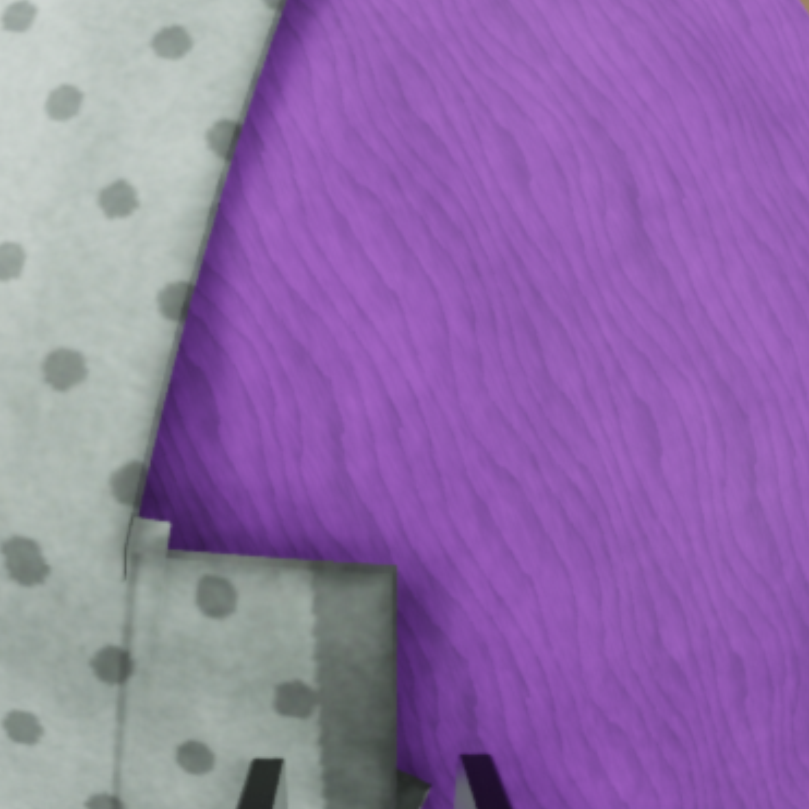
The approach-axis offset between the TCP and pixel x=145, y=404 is 1cm.
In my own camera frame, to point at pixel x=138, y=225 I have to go up.
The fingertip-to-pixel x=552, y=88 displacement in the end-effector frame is 4cm to the right, 14cm up and 2cm forward.
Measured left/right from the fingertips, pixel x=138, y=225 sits 5cm to the left.
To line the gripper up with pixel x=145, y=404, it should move 4cm to the left and 7cm up.
